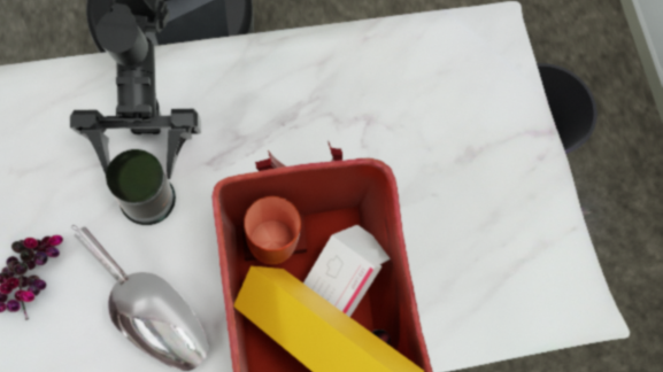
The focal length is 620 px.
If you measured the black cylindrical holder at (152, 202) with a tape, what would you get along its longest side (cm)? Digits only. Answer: 12.8
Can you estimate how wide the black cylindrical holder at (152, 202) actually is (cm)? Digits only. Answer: 7.8
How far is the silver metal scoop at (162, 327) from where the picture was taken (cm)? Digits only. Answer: 96.2
